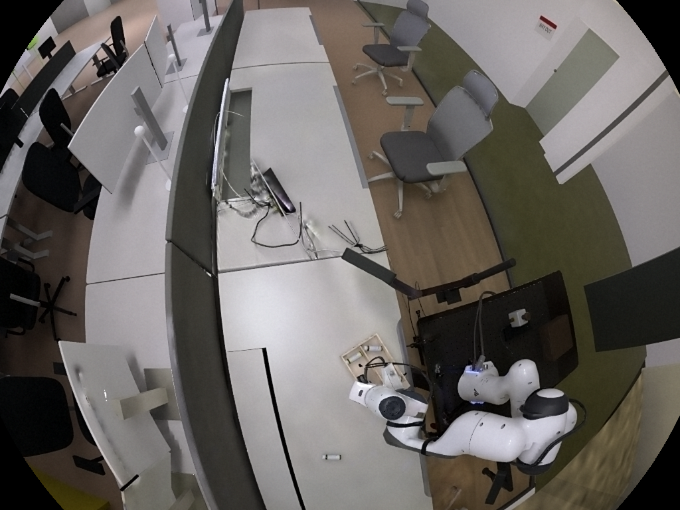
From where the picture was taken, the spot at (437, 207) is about 221.1 cm away.
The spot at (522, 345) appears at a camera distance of 107.9 cm.
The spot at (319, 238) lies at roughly 117.0 cm from the camera.
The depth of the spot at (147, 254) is 101.6 cm.
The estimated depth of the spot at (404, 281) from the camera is 193.6 cm.
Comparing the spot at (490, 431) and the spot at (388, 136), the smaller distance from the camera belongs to the spot at (490, 431).
